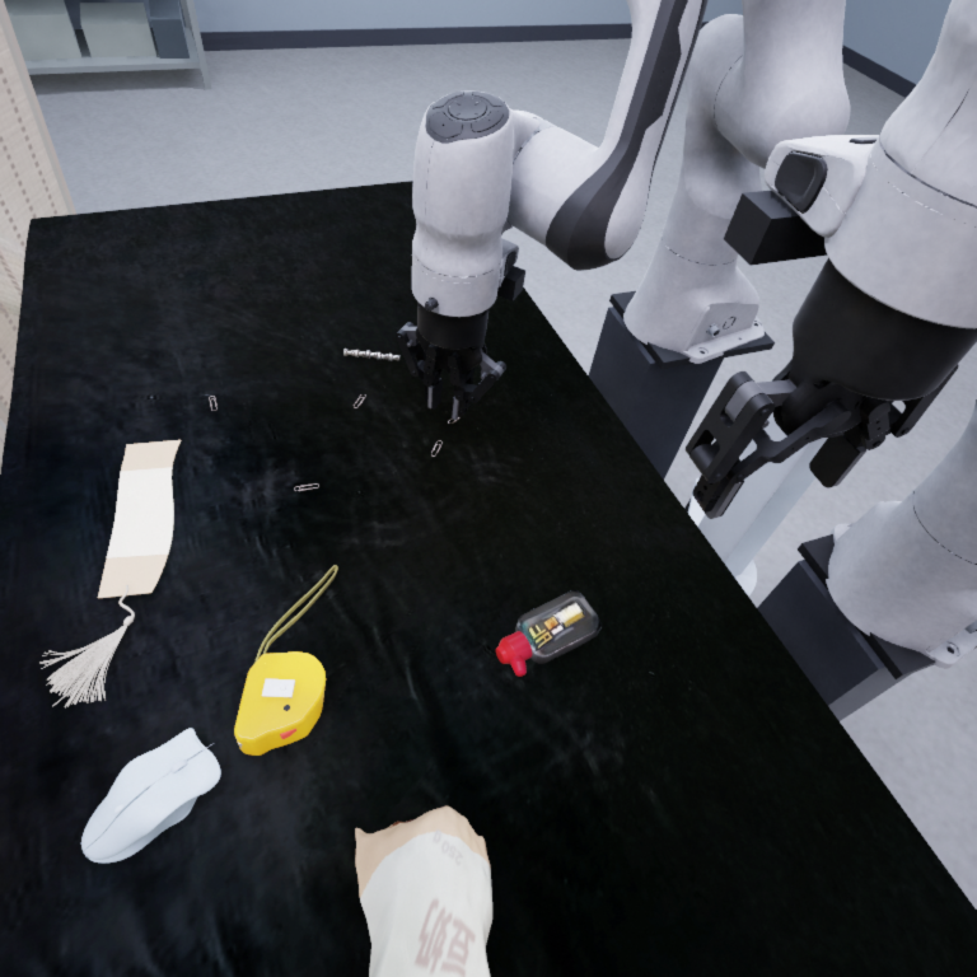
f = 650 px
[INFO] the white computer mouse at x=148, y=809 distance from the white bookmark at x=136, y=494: 13.6in.
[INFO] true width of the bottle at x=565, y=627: 2.0in.
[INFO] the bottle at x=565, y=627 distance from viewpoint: 25.4in.
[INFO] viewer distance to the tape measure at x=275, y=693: 22.5in.
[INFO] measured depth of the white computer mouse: 20.0in.
